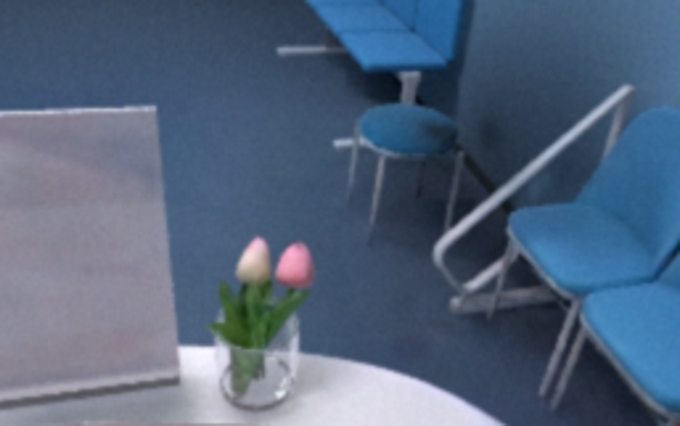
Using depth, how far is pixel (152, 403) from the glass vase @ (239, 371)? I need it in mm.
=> 105 mm
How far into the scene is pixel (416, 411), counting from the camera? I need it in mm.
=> 664 mm
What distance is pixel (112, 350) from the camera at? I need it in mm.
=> 642 mm
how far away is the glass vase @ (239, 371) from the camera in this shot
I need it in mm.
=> 617 mm
